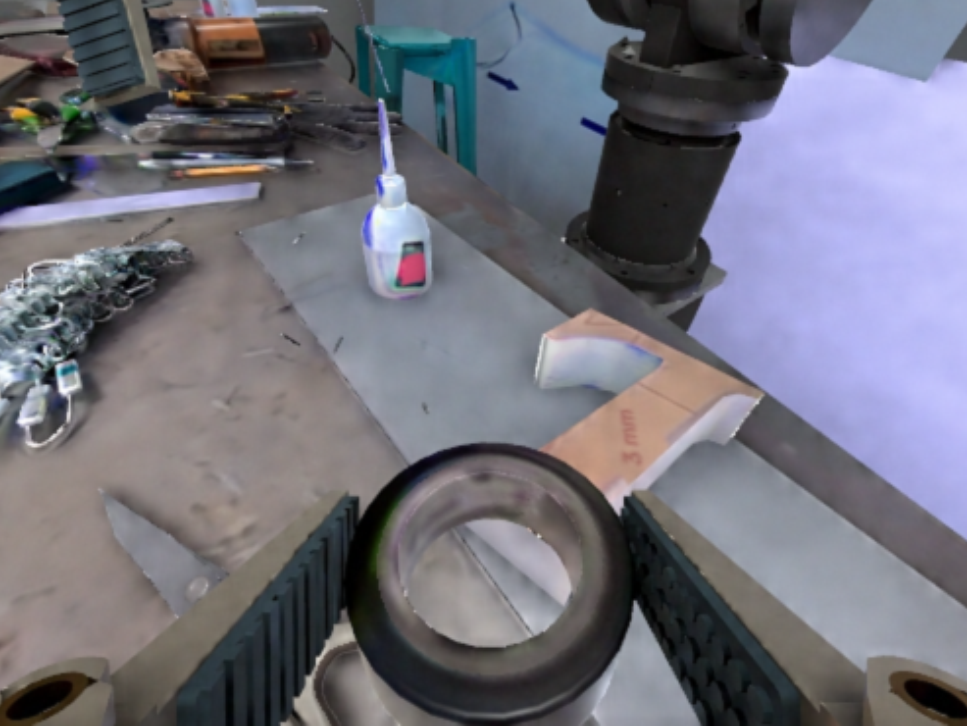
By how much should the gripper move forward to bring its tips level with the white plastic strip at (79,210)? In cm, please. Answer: Ignoring sideways offset, the white plastic strip at (79,210) is ahead of the fingertips along the tool axis by 25.4cm.
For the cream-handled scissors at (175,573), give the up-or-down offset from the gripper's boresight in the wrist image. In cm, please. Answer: For the arm to point straight at the cream-handled scissors at (175,573), its up/down shift in the gripper's own frame is 4.6cm down.
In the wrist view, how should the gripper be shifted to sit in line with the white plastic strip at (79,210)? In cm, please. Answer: To line the gripper up with the white plastic strip at (79,210), it should move 33.3cm to the left and 14.1cm up.
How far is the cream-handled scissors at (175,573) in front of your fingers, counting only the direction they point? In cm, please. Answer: Looking down the gripper's axis, the fingertips are behind the cream-handled scissors at (175,573) by 6.0cm.
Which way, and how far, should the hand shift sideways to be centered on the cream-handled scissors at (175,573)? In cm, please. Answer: The TCP must translate sideways to align with the cream-handled scissors at (175,573), by 11.8cm to the left.
